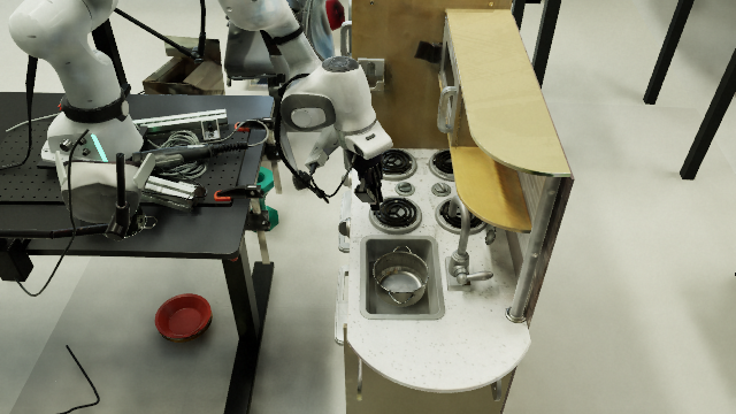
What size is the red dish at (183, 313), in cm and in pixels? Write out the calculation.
Real span ≈ 17.4 cm
Edge pixels: (155, 315), (210, 315)
Apparent span = 210 - 155 = 55 px
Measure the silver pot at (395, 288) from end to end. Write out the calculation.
Real span ≈ 13.5 cm
Edge pixels: (380, 257), (420, 298)
Apparent span = √((420 - 380)² + (298 - 257)²) = 57 px
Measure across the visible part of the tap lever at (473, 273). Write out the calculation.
Real span ≈ 7.0 cm
Edge pixels: (456, 277), (488, 271)
Apparent span = √((488 - 456)² + (277 - 271)²) = 33 px
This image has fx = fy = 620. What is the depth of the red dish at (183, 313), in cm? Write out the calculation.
Depth = focal length × real span / apparent span = 620 × 17.4 / 55 = 196.1 cm
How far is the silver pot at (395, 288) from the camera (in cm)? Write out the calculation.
Depth = focal length × real span / apparent span = 620 × 13.5 / 57 = 146.8 cm
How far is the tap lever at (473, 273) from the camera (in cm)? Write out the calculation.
Depth = focal length × real span / apparent span = 620 × 7.0 / 33 = 131.5 cm
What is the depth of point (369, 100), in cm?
121.0
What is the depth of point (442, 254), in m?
1.47
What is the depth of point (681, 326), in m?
2.02
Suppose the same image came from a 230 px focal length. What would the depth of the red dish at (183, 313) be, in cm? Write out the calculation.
Depth = focal length × real span / apparent span = 230 × 17.4 / 55 = 72.8 cm
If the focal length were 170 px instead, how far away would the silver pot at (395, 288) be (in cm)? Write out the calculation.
Depth = focal length × real span / apparent span = 170 × 13.5 / 57 = 40.3 cm
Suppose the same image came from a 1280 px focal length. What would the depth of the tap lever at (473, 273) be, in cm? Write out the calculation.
Depth = focal length × real span / apparent span = 1280 × 7.0 / 33 = 271.5 cm
